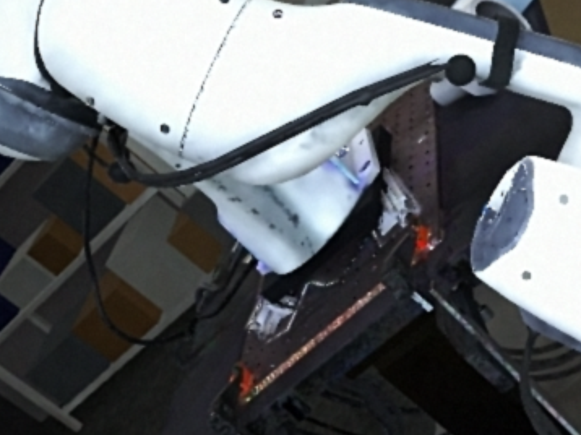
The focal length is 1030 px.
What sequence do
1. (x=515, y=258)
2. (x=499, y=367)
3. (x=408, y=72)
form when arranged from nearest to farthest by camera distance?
(x=515, y=258) < (x=408, y=72) < (x=499, y=367)

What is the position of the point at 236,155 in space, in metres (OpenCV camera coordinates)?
(-0.030, -0.035, 0.588)

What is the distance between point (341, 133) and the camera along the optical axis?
604 millimetres

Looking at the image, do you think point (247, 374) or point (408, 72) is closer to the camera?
point (408, 72)

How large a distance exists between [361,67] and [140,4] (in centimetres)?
12.9

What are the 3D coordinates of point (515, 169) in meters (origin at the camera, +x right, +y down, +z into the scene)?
(0.128, -0.027, 0.581)

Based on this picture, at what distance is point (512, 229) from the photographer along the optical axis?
0.53 meters

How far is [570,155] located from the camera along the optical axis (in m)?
0.62

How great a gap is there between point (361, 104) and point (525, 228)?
0.398ft

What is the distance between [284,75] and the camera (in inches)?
23.00

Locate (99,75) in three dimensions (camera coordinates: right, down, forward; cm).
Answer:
(-10.8, -8.1, 59.7)

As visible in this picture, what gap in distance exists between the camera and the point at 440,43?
1.958ft

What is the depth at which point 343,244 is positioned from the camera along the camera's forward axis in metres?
1.07

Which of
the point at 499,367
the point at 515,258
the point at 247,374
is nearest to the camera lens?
the point at 515,258

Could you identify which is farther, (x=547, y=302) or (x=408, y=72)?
(x=408, y=72)

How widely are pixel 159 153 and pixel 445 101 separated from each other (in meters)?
0.33

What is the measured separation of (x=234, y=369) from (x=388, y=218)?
8.90 inches

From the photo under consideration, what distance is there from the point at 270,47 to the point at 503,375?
45.6 centimetres

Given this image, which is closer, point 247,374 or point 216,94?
point 216,94

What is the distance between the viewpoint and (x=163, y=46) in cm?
58.3

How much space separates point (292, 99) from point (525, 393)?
0.23 m

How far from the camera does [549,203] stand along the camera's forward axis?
52.0 centimetres

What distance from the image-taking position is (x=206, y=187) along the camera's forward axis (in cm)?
106.3
